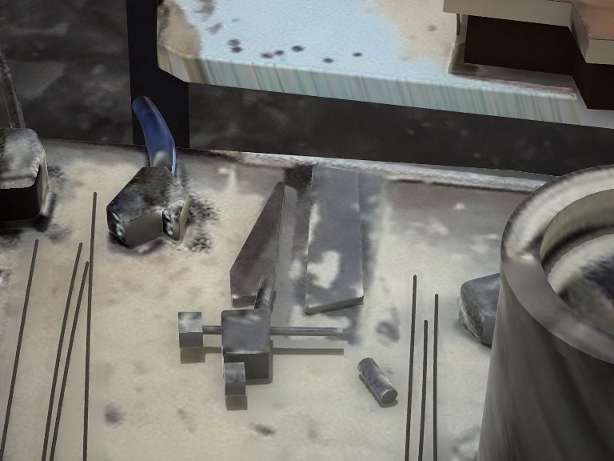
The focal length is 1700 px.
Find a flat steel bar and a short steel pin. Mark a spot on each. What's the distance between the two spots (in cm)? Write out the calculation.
Flat steel bar: pixel (336, 262), depth ≈ 76.6 cm
Short steel pin: pixel (381, 386), depth ≈ 70.3 cm
Gap in the image plane ≈ 5.4 cm
Depth gap = 76.6 - 70.3 = 6.3 cm
Total distance = √(gap in the image plane² + depth gap²) = √(5.4² + 6.3²) = 8.3 cm
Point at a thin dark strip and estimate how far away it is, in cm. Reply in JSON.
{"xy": [406, 457], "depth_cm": 68.1}
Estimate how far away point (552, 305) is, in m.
0.560
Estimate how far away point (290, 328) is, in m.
0.721
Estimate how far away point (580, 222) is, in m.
0.613
